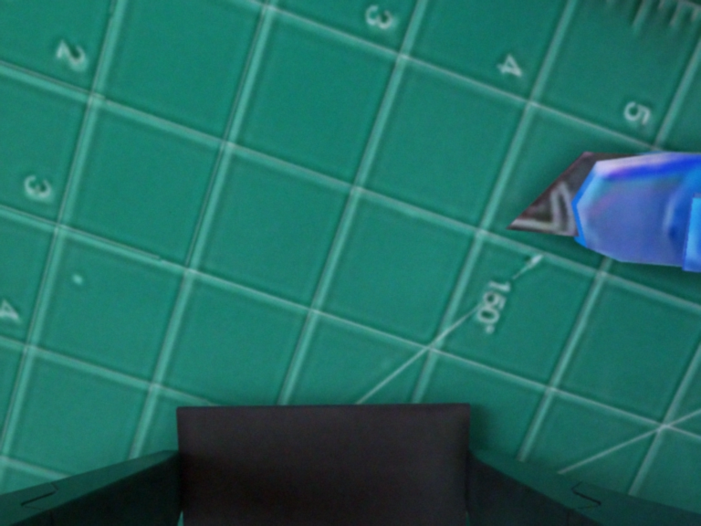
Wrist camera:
Range to the blue utility knife at x=642, y=195 in millimetres? Number only.

123

What distance separates the spot at pixel x=402, y=452 from the camera in millimetres? Number only.

142

distance camera the spot at pixel x=167, y=54
[millimetres] Number only.

127

How far would I have to move to get from the blue utility knife at x=642, y=195 to the spot at pixel x=72, y=392 in a straight line in millimetres? Number only.

115

